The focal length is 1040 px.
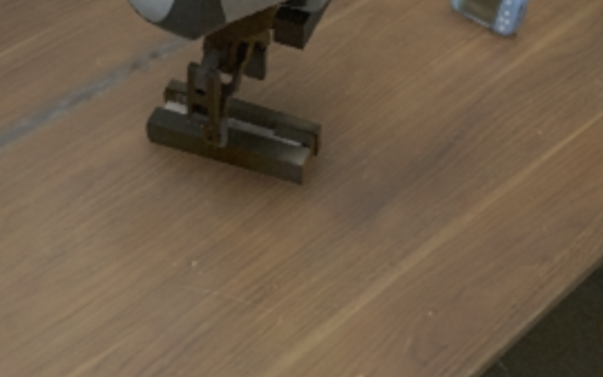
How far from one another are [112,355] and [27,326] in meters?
0.07

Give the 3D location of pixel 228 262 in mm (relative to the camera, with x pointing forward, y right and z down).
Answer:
(916, -63, 65)

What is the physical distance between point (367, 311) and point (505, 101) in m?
0.30

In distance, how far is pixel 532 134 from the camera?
1031 millimetres

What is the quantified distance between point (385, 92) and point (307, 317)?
0.29 m

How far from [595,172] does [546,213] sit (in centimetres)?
7.8

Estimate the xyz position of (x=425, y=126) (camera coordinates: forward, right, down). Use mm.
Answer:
(1032, 124, -63)

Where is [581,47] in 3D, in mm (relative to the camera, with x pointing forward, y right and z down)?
(1119, 308, -155)

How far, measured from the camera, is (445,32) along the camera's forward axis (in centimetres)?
112.4

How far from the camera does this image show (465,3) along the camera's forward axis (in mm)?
1125

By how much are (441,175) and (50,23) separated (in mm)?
437

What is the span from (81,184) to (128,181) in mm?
41

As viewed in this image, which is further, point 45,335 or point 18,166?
point 18,166

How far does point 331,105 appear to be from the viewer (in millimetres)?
1044

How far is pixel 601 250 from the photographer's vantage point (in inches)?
36.98

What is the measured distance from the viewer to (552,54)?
1.11 meters

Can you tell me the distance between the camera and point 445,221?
954mm

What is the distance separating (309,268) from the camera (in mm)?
915

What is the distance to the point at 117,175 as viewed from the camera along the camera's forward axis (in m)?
0.97

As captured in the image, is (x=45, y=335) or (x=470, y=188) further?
(x=470, y=188)
